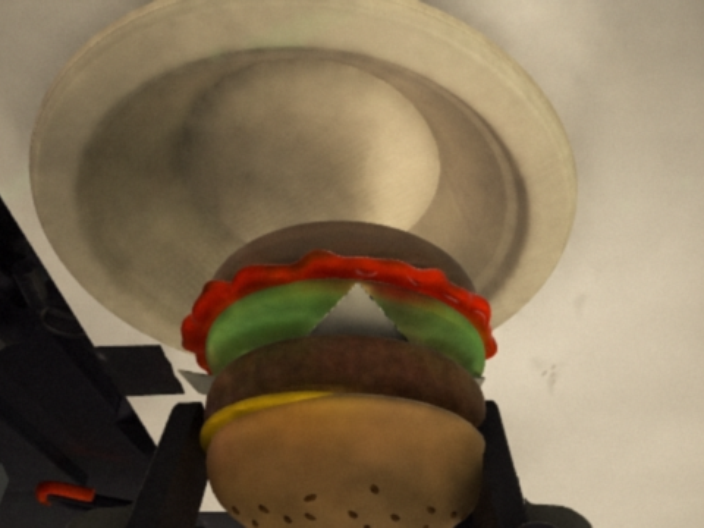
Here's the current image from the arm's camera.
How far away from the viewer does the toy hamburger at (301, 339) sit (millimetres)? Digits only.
121

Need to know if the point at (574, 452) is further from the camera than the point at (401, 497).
Yes.

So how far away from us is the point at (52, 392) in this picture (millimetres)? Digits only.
411

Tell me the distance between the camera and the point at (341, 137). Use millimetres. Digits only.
192

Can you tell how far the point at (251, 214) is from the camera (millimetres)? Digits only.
218

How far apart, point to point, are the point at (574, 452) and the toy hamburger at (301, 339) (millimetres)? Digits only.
321

